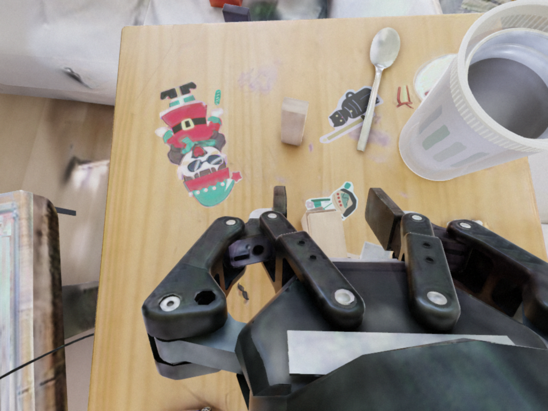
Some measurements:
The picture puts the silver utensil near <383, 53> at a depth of 34.5cm.
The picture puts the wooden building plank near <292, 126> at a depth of 28.2cm.
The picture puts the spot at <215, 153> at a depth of 33.0cm.
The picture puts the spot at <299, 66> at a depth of 34.8cm.
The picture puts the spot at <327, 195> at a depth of 31.8cm.
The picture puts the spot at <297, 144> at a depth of 32.6cm.
